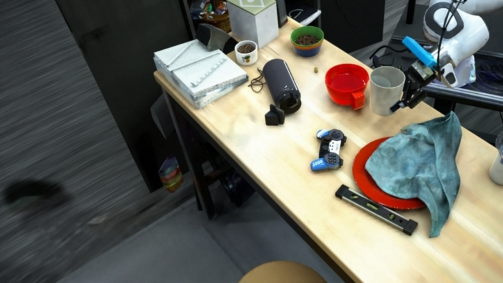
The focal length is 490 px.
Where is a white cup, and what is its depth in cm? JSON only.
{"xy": [381, 102], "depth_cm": 140.0}
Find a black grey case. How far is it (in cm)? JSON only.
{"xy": [209, 35], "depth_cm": 176.9}
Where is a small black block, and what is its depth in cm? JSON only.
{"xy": [274, 118], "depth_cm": 155.3}
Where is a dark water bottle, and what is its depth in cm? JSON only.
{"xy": [278, 74], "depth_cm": 160.6}
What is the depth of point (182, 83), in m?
1.67
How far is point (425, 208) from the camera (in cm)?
131.1
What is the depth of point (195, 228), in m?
2.53
